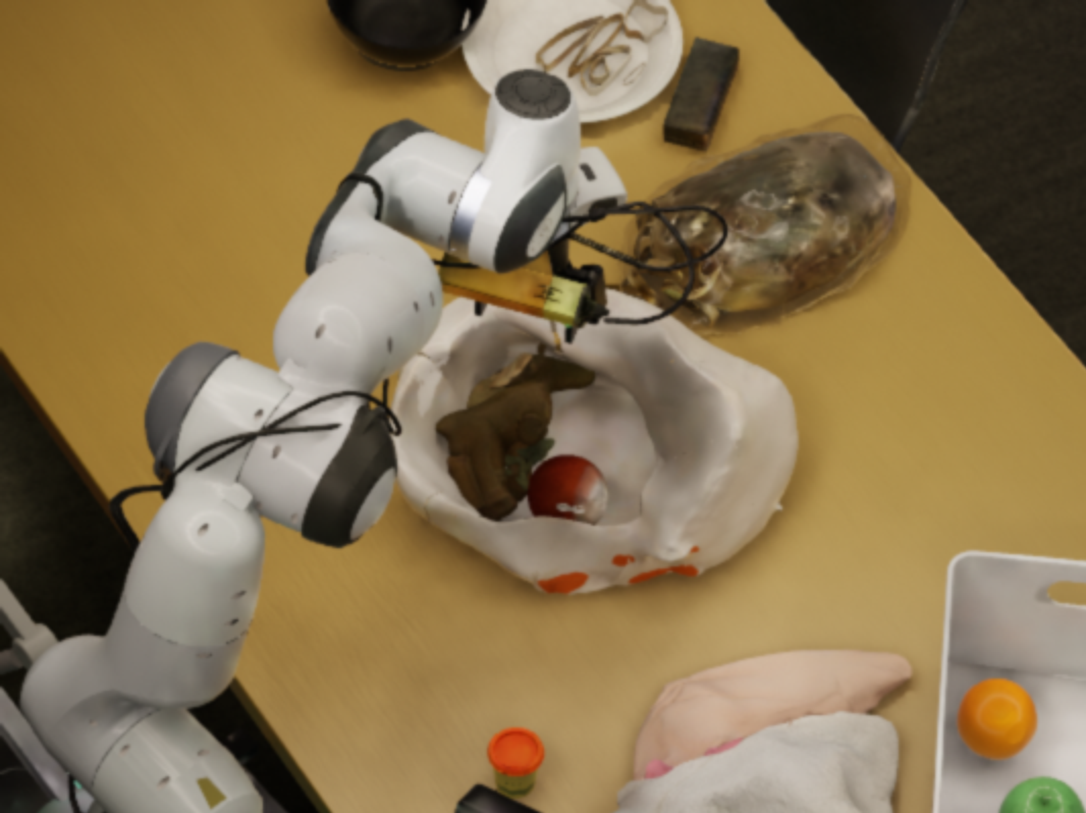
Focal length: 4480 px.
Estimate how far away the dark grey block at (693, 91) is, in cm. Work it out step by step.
Real span ≈ 5.4 cm
Endpoints: (676, 85), (724, 103)
Span in the image = √((724 − 676)² + (103 − 85)²) = 51 px
Depth = focal length × real span ÷ span in the image = 4480 × 5.4 ÷ 51 = 474.4 cm
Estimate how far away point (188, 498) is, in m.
3.686
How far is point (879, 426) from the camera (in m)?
4.460
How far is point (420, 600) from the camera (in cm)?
431.4
